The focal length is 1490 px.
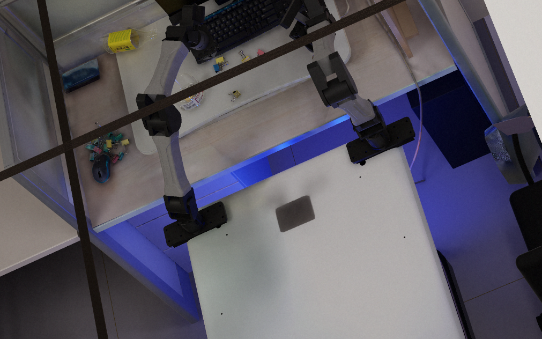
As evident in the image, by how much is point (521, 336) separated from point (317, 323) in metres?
0.872

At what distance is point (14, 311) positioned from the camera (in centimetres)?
551.6

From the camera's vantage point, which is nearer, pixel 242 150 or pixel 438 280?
pixel 438 280

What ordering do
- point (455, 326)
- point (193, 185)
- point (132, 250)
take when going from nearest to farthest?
point (455, 326)
point (193, 185)
point (132, 250)

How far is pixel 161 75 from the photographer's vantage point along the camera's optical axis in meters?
4.156

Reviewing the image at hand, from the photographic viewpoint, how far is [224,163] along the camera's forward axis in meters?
4.475

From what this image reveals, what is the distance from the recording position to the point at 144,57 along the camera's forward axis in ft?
15.458

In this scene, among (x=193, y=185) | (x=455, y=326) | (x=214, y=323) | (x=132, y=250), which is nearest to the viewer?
(x=455, y=326)

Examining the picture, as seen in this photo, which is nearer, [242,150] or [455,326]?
[455,326]

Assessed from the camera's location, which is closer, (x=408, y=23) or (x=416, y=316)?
(x=416, y=316)

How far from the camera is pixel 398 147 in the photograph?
4.246 m

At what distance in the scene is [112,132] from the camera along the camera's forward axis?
15.413 ft

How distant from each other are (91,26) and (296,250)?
107.1 centimetres

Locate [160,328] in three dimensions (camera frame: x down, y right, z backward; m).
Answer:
(0.557, -0.387, -5.216)

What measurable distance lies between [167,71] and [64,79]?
775mm

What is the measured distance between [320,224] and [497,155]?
634 millimetres

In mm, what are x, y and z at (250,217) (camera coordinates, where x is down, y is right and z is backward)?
(140, -59, -4335)

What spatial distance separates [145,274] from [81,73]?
68.1cm

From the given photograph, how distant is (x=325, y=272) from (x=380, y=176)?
32.0 centimetres

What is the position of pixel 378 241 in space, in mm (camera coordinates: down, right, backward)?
(198, 299, -4124)

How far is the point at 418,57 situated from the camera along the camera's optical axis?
4359 millimetres

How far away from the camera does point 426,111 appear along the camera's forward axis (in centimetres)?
470.4

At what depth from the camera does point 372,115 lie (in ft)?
13.490
